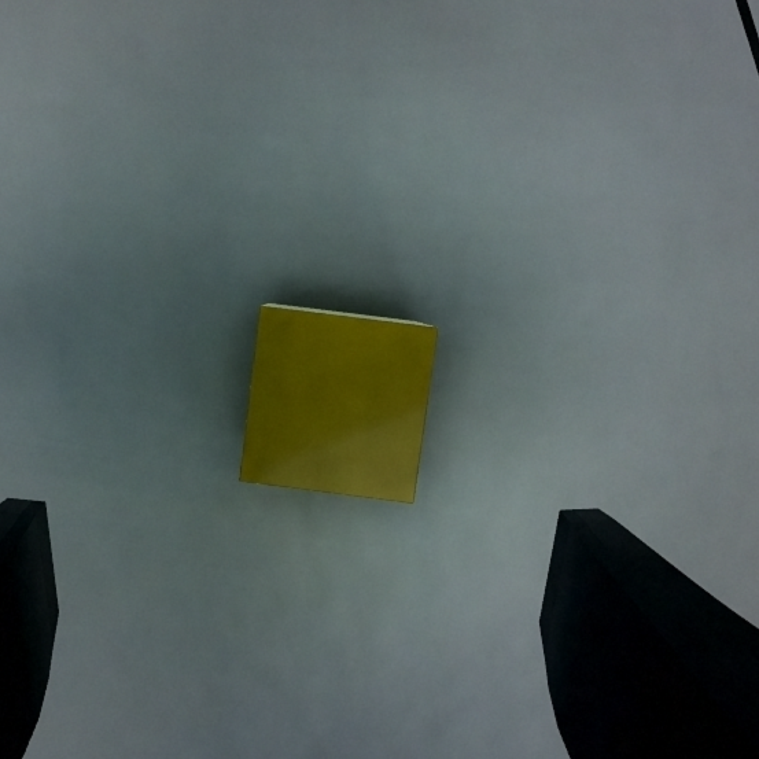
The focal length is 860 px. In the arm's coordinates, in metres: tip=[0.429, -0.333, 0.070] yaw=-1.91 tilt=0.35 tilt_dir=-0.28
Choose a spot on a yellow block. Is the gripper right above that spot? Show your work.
Yellow block: at (353, 438)
Where the gripper would land: (307, 452)
Gap right in the image ≈ 0.010 m
Gap up in the image ≈ 0.004 m
Image right, in the arm's axes = (cos(yaw), sin(yaw)) = (cos(-1.91), sin(-1.91)) = (-0.333, -0.943)
Image up, in the arm's axes = (-sin(yaw), cos(yaw)) = (0.943, -0.333)
Move = gap right · image right + gap up · image up = 0.010 · (-0.333, -0.943) + 0.004 · (0.943, -0.333) = (0.000, -0.011) m
Target = tip + move = (0.429, -0.333) + (0.000, -0.011) = (0.429, -0.344) m
Distance to move = √(0.000² + (-0.011)²) = 0.011 m
Lined up (within 0.02 m)? 0.011 < 0.02, so yes
